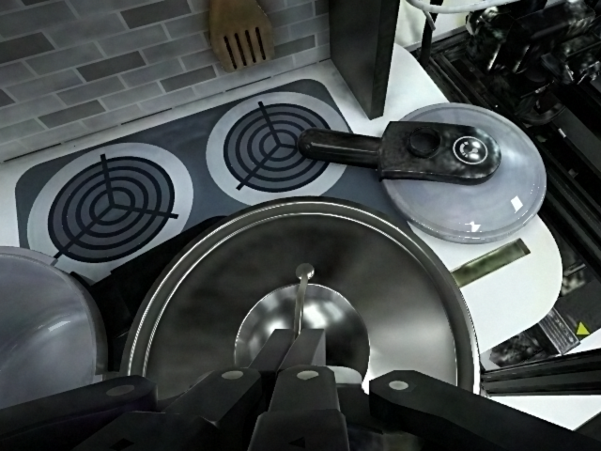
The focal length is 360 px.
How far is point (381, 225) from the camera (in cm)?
14.6
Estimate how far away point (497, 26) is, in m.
0.357
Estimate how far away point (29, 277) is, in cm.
18.8
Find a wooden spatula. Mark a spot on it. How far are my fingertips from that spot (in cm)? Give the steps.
Where the fingertips would meet: pixel (299, 361), depth ≈ 11.6 cm
Wooden spatula: pixel (234, 14), depth ≈ 25.7 cm
Ahead = object depth - fingertip depth = 25.7 - 11.6 = 14.1 cm
Right of the fingertips ≈ -6.6 cm
Down from the fingertips ≈ -19.3 cm
Total distance = √(ahead² + right² + down²) = √(14.1² + (-6.6)² + (-19.3)²) = 24.8 cm
